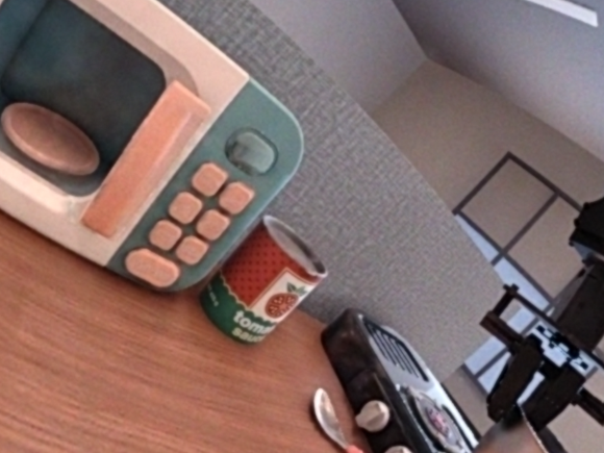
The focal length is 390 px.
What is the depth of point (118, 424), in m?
0.154
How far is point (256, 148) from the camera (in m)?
0.219
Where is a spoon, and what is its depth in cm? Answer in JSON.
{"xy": [325, 421], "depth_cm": 29.0}
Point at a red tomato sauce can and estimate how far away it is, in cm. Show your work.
Location: (245, 275)
Edges: (225, 261), (285, 316)
Size in the image = √((285 − 225)² + (316 − 261)²) = 81 px
Actual size ≈ 6.2 cm
Distance from the camera = focal length × actual size ÷ size in the image = 390 × 6.2 ÷ 81 = 29.9 cm
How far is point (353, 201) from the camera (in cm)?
39.1
